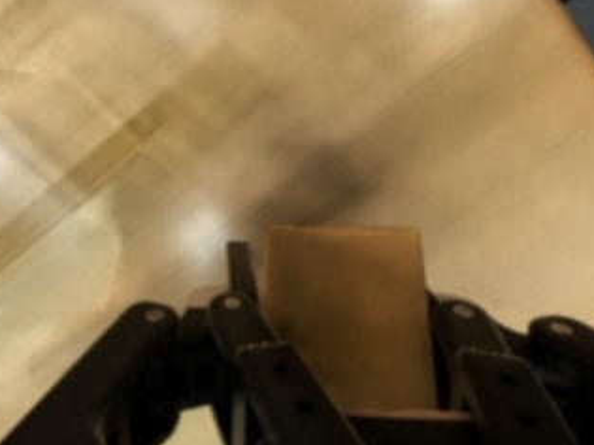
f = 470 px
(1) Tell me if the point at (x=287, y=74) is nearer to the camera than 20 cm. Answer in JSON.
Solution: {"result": true}
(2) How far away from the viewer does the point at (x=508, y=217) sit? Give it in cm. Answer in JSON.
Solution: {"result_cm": 19.7}
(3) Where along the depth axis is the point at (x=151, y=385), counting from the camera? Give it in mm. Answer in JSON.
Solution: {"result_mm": 112}
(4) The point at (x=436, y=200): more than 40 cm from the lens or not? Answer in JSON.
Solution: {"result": false}
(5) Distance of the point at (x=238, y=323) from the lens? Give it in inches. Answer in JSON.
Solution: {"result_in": 4.5}
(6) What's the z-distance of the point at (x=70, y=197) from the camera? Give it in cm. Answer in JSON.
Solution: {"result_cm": 16.2}
